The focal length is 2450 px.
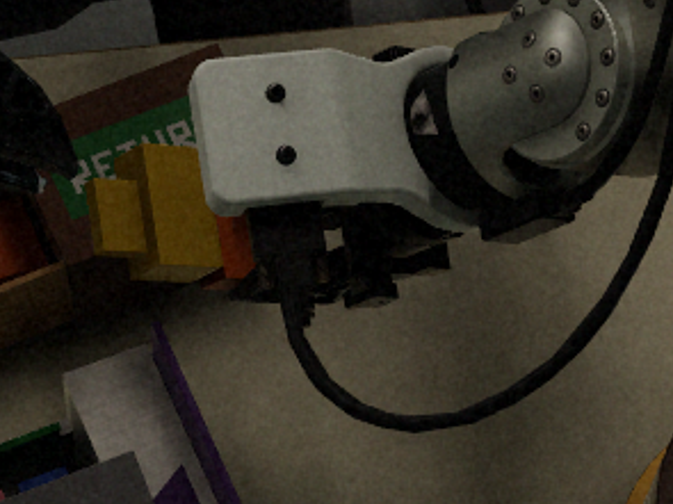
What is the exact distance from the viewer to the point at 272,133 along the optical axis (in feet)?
2.447

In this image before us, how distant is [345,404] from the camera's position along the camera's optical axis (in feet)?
2.390

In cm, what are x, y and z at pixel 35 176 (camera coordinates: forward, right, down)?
(83.1, -10.2, -2.6)

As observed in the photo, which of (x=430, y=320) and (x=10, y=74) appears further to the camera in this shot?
(x=430, y=320)

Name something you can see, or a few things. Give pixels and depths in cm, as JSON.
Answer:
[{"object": "yellow ink cartridge", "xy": [160, 208], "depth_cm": 83.8}]

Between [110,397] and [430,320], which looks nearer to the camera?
[110,397]

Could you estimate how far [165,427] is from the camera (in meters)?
0.860

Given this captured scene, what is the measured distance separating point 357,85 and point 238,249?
11.8 cm

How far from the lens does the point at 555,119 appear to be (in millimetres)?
719

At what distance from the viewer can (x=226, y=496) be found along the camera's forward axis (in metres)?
0.829

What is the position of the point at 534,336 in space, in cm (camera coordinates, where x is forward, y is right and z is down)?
(97.5, 7.9, 3.4)

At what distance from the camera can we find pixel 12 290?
36.22 inches

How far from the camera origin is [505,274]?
987 mm

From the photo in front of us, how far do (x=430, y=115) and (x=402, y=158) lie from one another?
1.6 cm

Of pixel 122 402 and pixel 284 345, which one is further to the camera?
pixel 284 345

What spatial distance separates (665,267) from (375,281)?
24.0cm

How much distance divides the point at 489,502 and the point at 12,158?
0.251 m

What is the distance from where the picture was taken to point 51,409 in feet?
3.117
